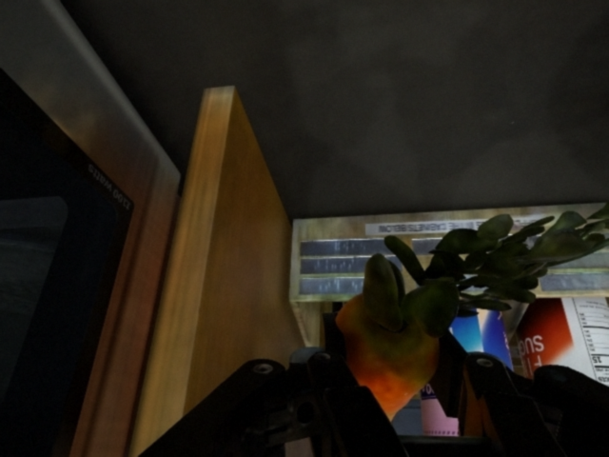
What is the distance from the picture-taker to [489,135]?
0.877ft

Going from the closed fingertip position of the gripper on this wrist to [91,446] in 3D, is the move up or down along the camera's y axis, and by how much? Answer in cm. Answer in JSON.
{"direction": "down", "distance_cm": 5.6}

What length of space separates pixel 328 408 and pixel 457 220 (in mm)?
289

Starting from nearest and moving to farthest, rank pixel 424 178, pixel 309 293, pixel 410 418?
pixel 424 178 < pixel 309 293 < pixel 410 418

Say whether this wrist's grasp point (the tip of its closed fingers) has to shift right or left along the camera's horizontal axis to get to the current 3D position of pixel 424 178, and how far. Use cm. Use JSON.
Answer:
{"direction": "right", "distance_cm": 6.5}

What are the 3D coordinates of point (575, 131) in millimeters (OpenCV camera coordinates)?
(181, -64, 261)

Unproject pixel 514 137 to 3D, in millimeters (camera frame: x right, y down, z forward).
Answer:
(144, -62, 268)

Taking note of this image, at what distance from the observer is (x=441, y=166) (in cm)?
29.9

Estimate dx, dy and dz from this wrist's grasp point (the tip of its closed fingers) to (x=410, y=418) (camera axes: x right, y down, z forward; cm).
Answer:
(12.2, 22.8, 40.0)

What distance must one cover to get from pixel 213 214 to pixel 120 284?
69mm

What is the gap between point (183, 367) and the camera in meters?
0.16

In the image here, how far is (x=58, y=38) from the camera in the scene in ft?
0.57

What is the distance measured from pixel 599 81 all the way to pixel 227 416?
0.862 feet

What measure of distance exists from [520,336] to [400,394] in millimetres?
271

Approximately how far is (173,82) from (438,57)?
15.4cm

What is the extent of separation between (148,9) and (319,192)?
18.6 cm

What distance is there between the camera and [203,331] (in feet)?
0.57

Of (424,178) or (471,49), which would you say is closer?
(471,49)

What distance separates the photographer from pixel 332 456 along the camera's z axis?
3.75 inches

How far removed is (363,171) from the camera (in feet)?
1.01

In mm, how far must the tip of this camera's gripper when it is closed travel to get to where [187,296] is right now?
86

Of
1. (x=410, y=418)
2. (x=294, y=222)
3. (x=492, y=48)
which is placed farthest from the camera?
(x=410, y=418)

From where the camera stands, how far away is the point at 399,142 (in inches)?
10.89

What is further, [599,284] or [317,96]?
[599,284]

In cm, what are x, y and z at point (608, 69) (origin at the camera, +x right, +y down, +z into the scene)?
(16.9, -8.8, 21.7)

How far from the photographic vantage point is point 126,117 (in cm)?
22.5

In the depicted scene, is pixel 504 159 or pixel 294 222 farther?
pixel 294 222
